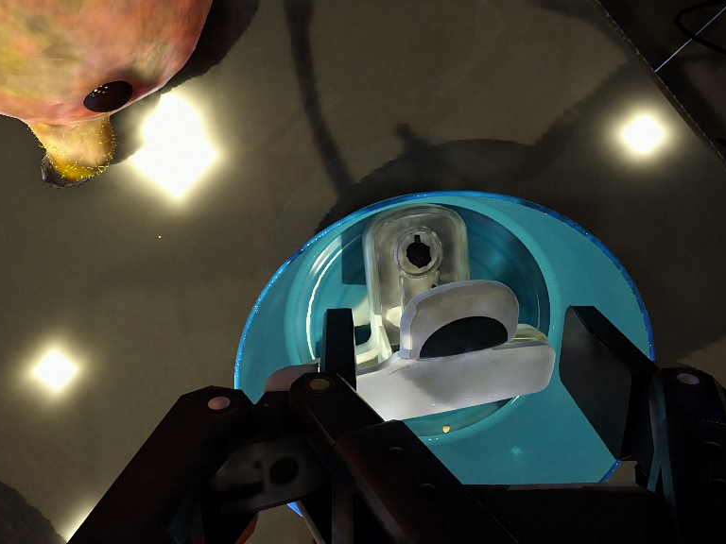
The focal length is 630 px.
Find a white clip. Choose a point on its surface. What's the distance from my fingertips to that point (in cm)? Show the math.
Where the fingertips would meet: at (454, 331), depth ≈ 16.9 cm
White clip: at (440, 314), depth ≈ 16.1 cm
Forward = object depth − fingertip depth = 16.1 − 16.9 = -0.8 cm
Right of the fingertips ≈ -0.5 cm
Down from the fingertips ≈ -0.5 cm
Distance = √(forward² + right² + down²) = √((-0.8)² + (-0.5)² + (-0.5)²) = 1.1 cm
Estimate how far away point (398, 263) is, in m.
0.197
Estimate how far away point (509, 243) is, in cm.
21.2
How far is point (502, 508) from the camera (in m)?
0.092
